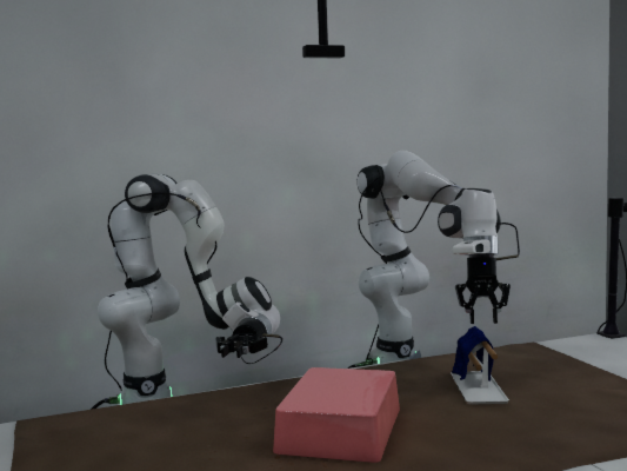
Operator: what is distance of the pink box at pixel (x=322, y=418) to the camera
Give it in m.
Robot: 1.50 m
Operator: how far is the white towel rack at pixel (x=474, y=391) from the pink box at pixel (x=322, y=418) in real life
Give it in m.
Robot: 0.55 m
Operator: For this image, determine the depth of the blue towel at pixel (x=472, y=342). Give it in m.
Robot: 1.89 m
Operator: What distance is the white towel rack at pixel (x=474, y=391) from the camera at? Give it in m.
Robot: 1.87 m
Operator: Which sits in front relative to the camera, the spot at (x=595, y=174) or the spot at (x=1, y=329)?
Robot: The spot at (x=1, y=329)
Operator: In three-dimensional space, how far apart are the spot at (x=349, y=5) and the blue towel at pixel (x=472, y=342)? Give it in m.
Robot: 1.37 m
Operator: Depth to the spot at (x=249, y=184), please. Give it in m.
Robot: 2.53 m
